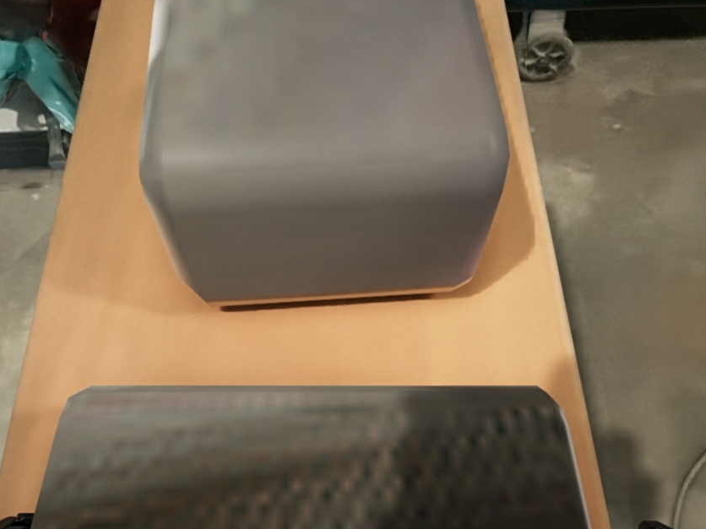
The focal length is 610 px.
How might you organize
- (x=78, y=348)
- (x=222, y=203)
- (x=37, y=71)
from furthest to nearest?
(x=37, y=71) > (x=78, y=348) > (x=222, y=203)

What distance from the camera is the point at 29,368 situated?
141mm

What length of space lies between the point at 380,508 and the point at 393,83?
76 mm

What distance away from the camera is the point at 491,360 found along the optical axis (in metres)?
0.145

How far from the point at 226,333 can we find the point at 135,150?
0.064 metres

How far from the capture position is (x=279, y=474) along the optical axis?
8.5 centimetres

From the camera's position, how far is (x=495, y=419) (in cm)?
9.1

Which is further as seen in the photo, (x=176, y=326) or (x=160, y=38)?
(x=176, y=326)

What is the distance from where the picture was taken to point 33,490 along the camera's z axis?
127mm

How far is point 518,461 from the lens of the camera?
0.287 ft

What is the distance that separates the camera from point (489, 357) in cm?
14.5

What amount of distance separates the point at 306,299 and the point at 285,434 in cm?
5.7

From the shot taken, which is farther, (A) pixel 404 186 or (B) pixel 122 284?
(B) pixel 122 284

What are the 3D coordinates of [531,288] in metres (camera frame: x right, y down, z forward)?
(0.045, 0.006, 0.155)

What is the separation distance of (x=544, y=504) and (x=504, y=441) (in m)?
0.010

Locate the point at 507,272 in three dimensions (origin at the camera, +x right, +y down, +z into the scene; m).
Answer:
(0.040, 0.002, 0.157)

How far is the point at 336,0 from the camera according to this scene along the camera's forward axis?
129mm
